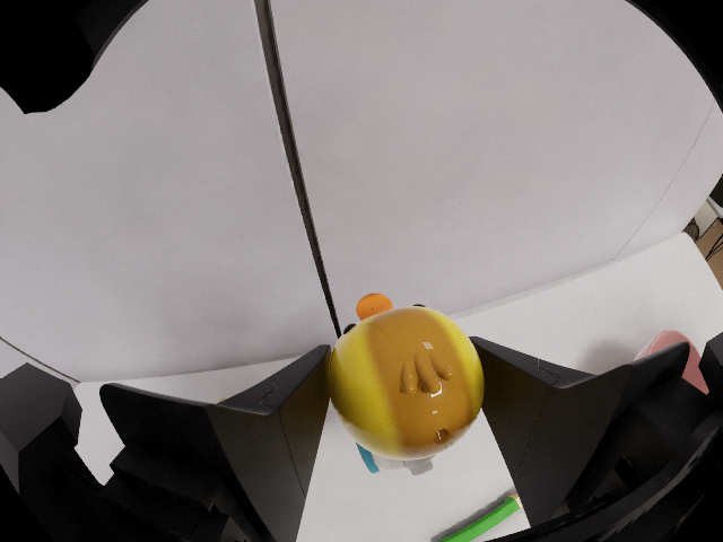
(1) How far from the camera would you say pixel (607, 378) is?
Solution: 0.035 meters.
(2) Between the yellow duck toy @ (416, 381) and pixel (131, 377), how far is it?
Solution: 0.359 meters.
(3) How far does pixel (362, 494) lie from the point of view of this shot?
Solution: 0.185 meters.
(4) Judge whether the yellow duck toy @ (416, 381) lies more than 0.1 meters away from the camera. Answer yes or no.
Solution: No.
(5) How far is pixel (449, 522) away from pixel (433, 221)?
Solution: 0.243 meters.
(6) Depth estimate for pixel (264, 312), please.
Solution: 0.192 meters.
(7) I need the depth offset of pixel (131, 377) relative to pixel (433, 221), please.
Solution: 0.088 meters.
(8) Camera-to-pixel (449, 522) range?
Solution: 0.163 meters.
